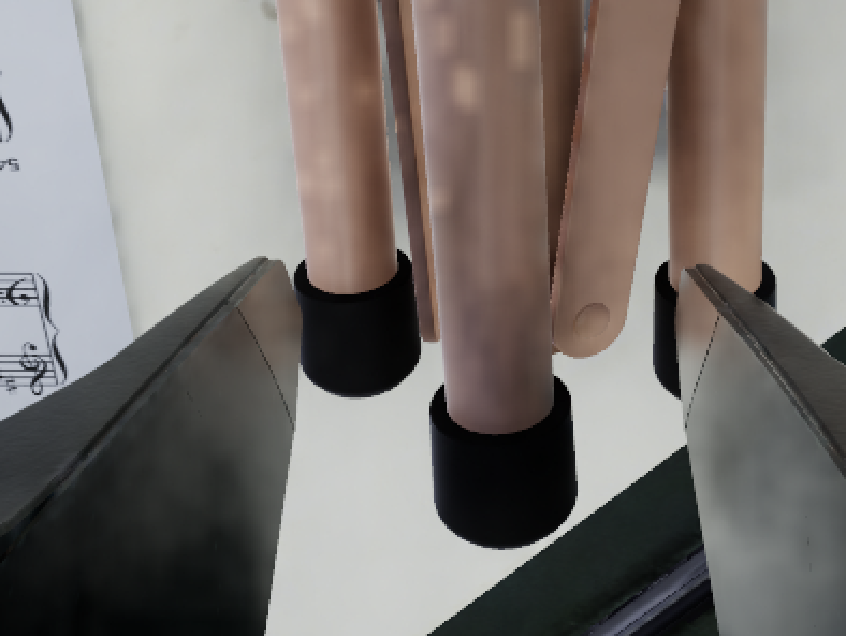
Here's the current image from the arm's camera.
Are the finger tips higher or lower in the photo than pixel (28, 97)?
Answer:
Lower
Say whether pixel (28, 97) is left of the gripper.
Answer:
Yes
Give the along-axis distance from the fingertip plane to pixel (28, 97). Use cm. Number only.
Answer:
6.5
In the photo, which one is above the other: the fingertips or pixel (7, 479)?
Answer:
The fingertips
